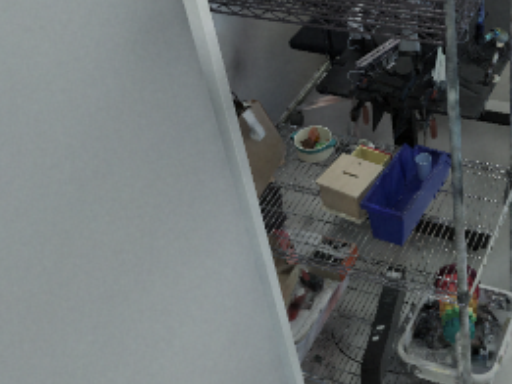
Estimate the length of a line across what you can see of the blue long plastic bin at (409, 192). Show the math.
True size ~ 16.5 cm
Edge pixels: (380, 174), (427, 205)
Size in the image = sqrt((427 - 380)**2 + (205 - 174)**2) = 56 px
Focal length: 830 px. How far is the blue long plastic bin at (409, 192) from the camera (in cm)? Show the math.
Distance = focal length * true size / size in the image = 830 * 16.5 / 56 = 244.6 cm
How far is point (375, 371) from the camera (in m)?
2.62
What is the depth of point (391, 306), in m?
2.80
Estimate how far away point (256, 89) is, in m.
3.86
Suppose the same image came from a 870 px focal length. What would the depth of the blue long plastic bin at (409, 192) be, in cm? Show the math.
Distance = focal length * true size / size in the image = 870 * 16.5 / 56 = 256.3 cm
